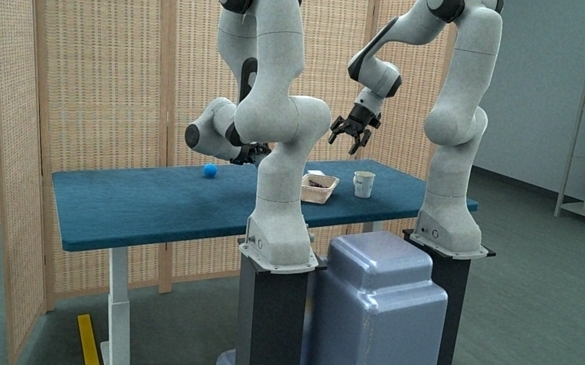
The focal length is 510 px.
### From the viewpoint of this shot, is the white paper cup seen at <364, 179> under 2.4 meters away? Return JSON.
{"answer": true}

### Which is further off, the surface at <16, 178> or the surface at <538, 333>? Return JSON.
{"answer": "surface at <538, 333>"}

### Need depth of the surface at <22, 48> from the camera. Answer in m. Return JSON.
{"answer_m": 1.84}

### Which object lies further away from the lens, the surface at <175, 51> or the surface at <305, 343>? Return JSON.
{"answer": "surface at <175, 51>"}

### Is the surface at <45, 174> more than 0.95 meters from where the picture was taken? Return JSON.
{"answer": true}

